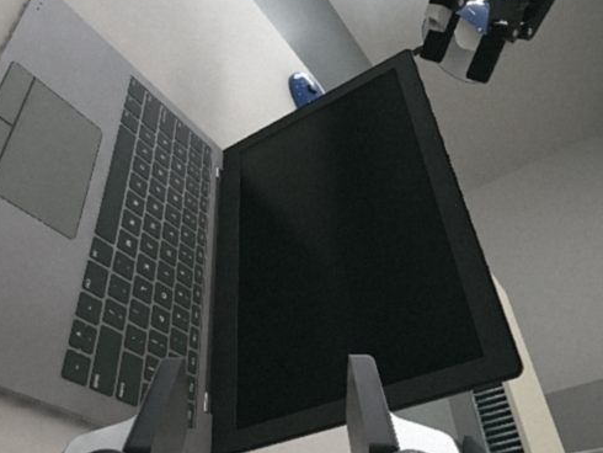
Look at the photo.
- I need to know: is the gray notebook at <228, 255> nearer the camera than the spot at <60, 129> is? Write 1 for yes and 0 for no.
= 0
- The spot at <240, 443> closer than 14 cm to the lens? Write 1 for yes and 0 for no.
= 0
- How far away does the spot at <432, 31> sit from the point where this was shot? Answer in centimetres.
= 43.2
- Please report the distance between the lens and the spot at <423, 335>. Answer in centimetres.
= 31.7
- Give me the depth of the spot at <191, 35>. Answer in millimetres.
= 624
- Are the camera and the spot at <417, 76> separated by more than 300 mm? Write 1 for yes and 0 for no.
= 1
